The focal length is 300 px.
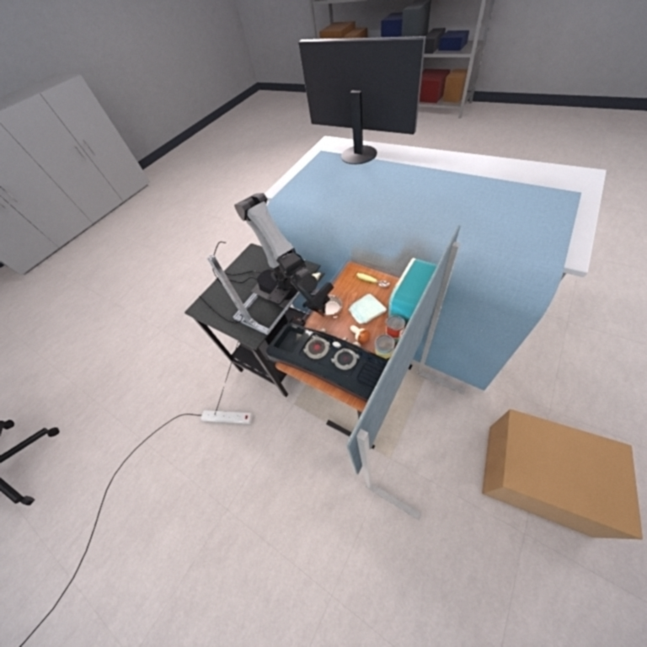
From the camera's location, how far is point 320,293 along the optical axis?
3.283ft

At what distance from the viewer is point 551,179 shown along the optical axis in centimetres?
131.1

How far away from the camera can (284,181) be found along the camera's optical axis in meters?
1.62

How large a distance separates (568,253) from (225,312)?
1.36 metres

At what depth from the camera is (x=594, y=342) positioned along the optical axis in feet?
5.49

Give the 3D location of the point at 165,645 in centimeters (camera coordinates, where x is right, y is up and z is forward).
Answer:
(-64.7, -131.9, 121.5)

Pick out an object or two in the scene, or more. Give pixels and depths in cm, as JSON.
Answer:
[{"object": "carton", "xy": [569, 480], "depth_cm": 110.5}, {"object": "power strip", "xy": [229, 415], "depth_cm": 170.0}, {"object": "blue cloth", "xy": [370, 308], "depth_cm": 117.9}, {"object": "toy stove", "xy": [360, 376], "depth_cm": 98.5}]

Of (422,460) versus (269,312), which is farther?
(422,460)

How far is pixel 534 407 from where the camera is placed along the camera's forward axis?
1526 mm

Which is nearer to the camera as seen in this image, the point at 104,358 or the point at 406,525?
the point at 406,525

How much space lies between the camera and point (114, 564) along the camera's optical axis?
1402 millimetres

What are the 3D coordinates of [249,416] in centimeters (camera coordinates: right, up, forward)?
(-41.7, -52.7, 168.1)

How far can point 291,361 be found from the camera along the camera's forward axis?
41.43 inches

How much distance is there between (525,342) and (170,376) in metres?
2.20

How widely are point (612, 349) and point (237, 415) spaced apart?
6.955ft

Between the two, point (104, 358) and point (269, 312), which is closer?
point (269, 312)

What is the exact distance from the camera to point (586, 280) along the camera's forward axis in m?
1.91

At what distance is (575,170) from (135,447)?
8.660 ft
